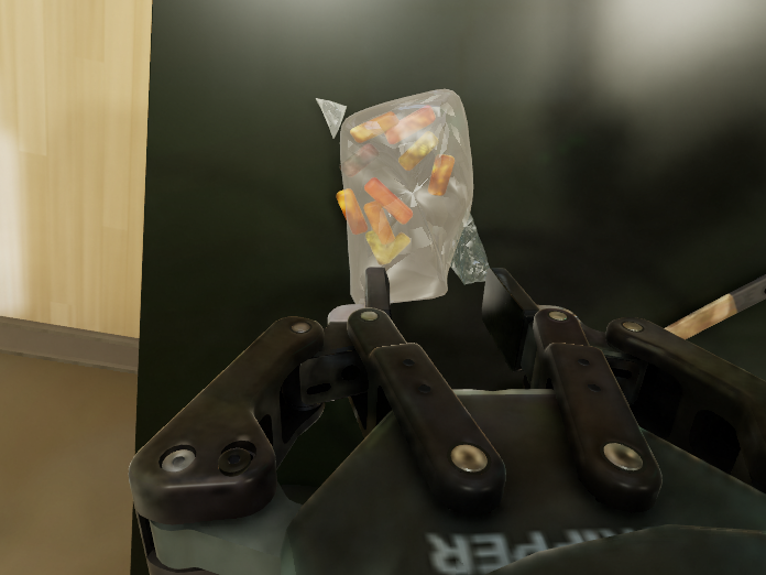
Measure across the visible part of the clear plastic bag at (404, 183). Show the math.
Real size ≈ 13.2 cm
Opposite edges: (392, 100), (422, 299)
Size in pixels = sqrt((422 - 392)^2 + (299 - 100)^2) = 201 px
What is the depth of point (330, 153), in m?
0.302
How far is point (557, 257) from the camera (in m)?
0.329
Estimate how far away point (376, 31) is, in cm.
27.9
